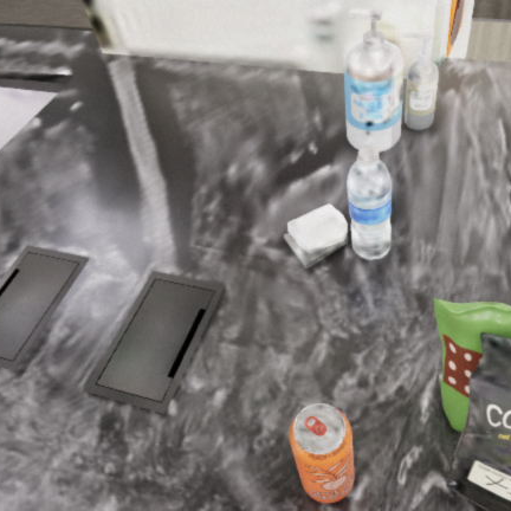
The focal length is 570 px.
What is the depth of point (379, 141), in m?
1.043
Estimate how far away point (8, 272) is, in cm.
98.2
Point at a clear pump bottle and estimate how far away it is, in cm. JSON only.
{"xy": [362, 82], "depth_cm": 95.2}
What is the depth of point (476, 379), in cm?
62.1
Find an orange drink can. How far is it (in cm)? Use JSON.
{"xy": [315, 439], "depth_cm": 58.2}
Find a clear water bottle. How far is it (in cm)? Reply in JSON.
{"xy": [375, 191], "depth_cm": 78.7}
